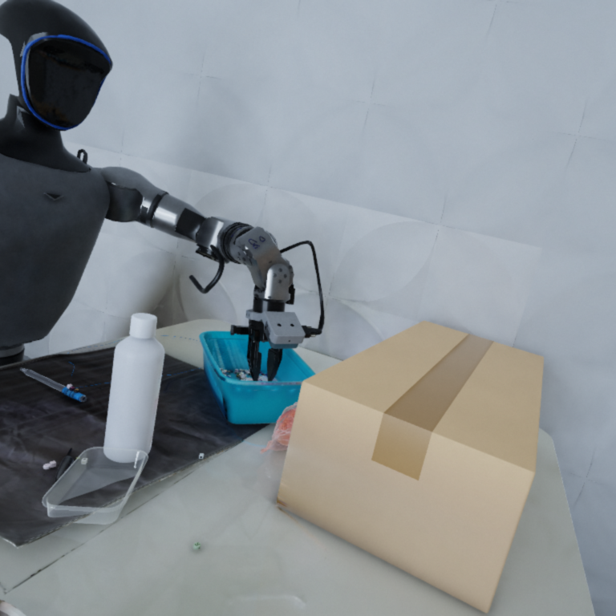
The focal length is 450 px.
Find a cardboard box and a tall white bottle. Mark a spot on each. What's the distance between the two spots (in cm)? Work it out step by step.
Cardboard box: at (373, 431), depth ≈ 43.2 cm
Tall white bottle: at (137, 425), depth ≈ 48.5 cm
Gap in the image plane ≈ 25.2 cm
Depth gap = 48.5 − 43.2 = 5.3 cm
Straight-line distance = √(gap in the image plane² + depth gap²) = √(25.2² + 5.3²) = 25.8 cm
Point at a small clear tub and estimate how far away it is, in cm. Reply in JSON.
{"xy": [86, 473], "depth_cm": 46.5}
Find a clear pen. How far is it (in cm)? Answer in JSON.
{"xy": [76, 394], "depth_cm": 59.5}
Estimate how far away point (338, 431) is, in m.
0.447
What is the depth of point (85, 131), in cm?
113.2
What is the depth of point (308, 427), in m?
0.460
